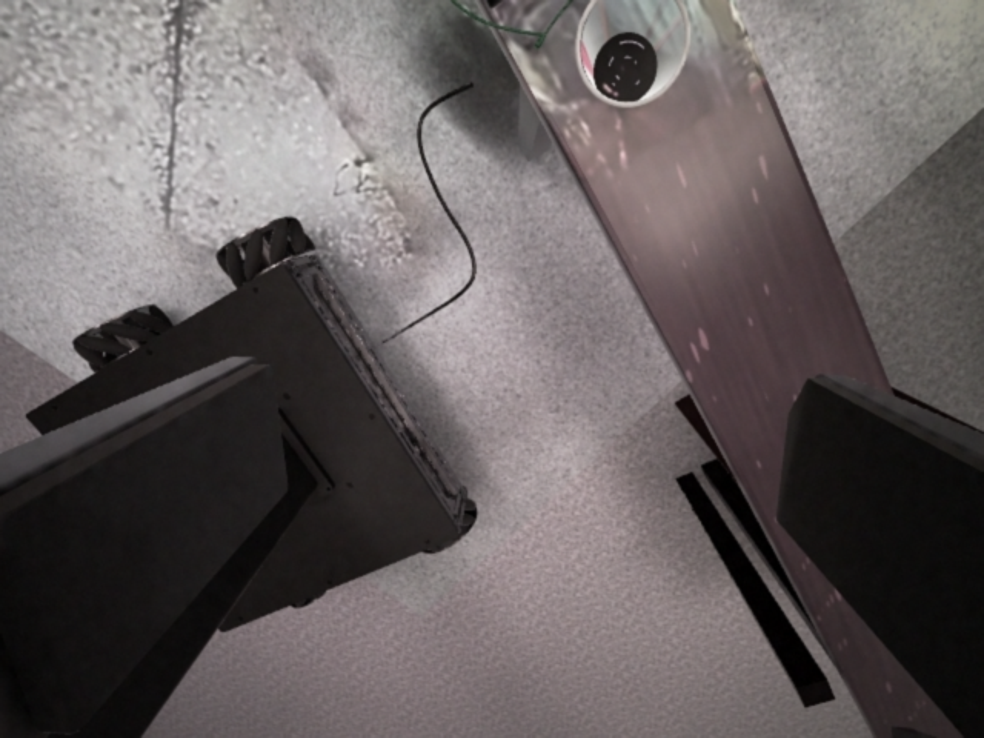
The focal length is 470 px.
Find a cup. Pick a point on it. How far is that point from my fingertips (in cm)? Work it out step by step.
Where the fingertips would meet: pixel (526, 438), depth ≈ 7.5 cm
Cup: pixel (626, 65), depth ≈ 35.6 cm
Ahead = object depth - fingertip depth = 35.6 - 7.5 = 28.1 cm
Right of the fingertips ≈ 9.7 cm
Down from the fingertips ≈ -24.2 cm
Total distance = √(ahead² + right² + down²) = √(28.1² + 9.7² + (-24.2)²) = 38.3 cm
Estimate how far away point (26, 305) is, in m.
1.02
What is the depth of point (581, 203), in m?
0.89
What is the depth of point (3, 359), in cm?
106.6
